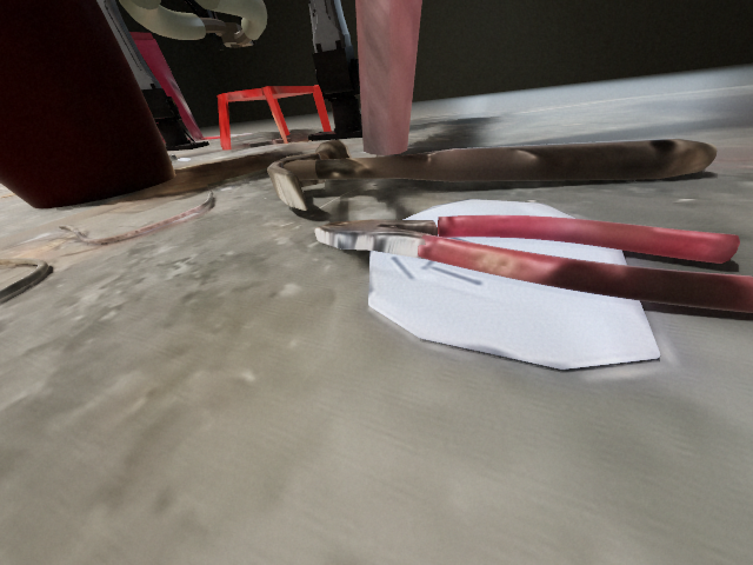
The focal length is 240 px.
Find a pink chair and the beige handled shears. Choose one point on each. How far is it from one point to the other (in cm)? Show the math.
Pink chair: at (387, 41), depth ~ 20.5 cm
Beige handled shears: at (179, 26), depth ~ 11.0 cm
Gap in the image plane ~ 13.5 cm
Depth gap = 20.5 - 11.0 = 9.5 cm
Total distance = sqrt(gap in the image plane**2 + depth gap**2) = sqrt(13.5**2 + 9.5**2) = 16.5 cm
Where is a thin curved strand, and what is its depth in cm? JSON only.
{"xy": [102, 239], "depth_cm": 17.4}
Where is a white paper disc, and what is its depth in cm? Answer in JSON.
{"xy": [548, 319], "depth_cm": 7.8}
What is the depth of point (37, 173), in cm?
25.8
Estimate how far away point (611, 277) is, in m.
0.077
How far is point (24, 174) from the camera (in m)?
0.256
